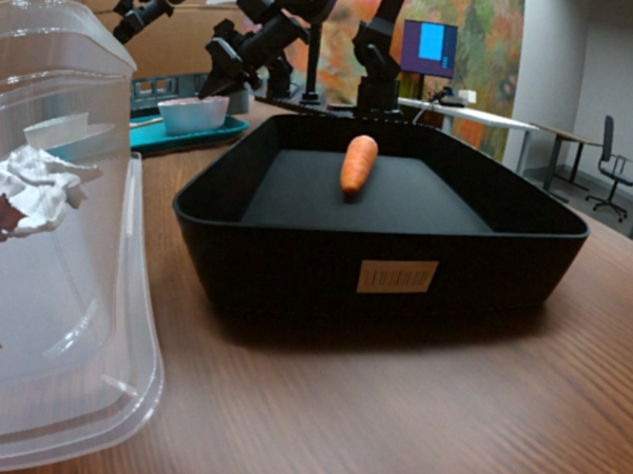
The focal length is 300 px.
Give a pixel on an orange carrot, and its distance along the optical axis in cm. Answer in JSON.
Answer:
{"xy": [362, 165], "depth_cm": 22.9}

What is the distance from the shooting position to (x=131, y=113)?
0.508 meters

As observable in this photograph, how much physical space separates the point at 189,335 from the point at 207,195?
0.209 feet

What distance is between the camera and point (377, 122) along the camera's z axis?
12.45 inches

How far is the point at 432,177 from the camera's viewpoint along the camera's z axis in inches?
10.63

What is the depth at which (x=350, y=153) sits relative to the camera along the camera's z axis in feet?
0.809

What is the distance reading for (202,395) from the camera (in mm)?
82

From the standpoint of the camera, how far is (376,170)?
11.00 inches

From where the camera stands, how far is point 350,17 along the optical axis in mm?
1329

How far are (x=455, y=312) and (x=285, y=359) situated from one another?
0.247ft

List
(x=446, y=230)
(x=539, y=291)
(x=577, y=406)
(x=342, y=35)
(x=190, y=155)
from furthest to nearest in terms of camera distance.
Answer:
(x=342, y=35) → (x=190, y=155) → (x=446, y=230) → (x=539, y=291) → (x=577, y=406)

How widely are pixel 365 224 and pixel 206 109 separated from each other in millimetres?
334

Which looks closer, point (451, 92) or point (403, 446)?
point (403, 446)

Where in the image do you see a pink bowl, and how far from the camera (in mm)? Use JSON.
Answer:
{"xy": [185, 121], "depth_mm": 384}

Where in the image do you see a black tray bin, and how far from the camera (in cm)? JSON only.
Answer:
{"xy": [426, 217], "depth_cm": 19.1}

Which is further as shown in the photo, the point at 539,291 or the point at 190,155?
the point at 190,155

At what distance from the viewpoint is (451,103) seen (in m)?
1.316

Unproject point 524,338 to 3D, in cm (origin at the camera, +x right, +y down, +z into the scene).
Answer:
(8.8, 4.6, 10.0)

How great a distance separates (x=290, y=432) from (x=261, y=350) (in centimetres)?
3.4

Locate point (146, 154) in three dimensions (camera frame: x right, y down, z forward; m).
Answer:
(-0.216, -0.099, 0.321)
